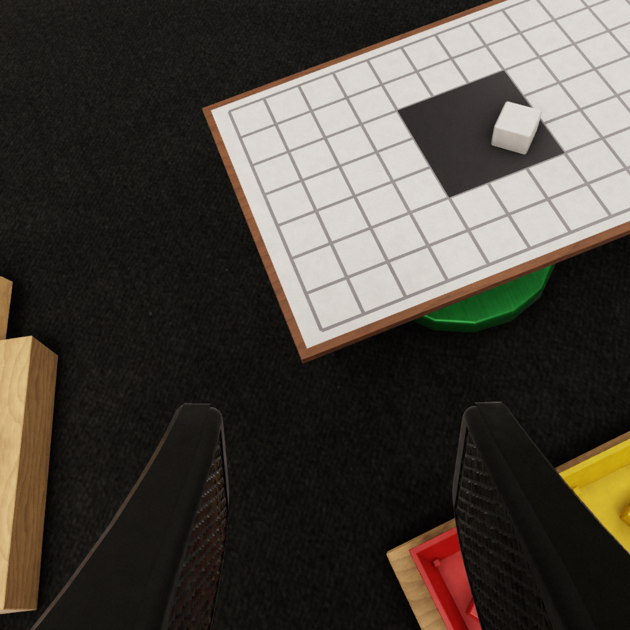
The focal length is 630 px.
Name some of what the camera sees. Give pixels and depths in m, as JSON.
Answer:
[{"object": "white block", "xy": [515, 125], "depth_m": 0.249}]

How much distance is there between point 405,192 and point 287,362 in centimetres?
12.2

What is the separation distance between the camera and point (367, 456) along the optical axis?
310 mm

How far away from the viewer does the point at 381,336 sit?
337mm

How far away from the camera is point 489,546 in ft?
0.272

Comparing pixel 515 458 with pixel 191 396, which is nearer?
pixel 515 458

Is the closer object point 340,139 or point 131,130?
point 340,139

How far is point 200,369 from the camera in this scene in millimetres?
341

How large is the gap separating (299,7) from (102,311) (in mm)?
263

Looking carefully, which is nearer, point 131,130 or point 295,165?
point 295,165

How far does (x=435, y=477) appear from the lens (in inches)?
11.90

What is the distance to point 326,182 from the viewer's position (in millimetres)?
263

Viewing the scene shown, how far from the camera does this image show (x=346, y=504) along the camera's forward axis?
302 mm

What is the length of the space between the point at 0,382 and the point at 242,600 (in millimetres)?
161

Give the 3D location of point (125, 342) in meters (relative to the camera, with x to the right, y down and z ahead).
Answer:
(-0.107, 0.015, 0.354)

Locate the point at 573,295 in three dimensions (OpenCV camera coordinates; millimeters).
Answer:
(137, -11, 334)

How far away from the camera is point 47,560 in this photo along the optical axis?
0.307 m

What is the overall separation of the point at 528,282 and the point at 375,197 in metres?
0.114
